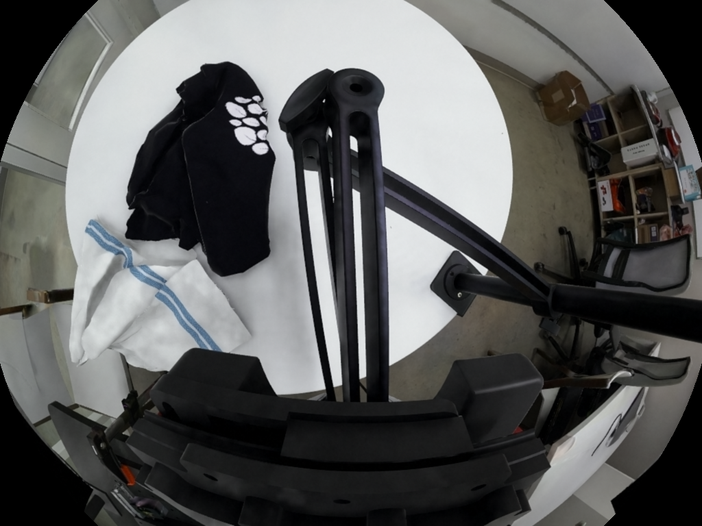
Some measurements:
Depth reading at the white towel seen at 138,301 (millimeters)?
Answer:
243 millimeters.
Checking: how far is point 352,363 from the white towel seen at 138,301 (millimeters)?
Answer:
314 millimeters.
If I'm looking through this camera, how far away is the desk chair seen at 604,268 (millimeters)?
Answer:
872 millimeters.
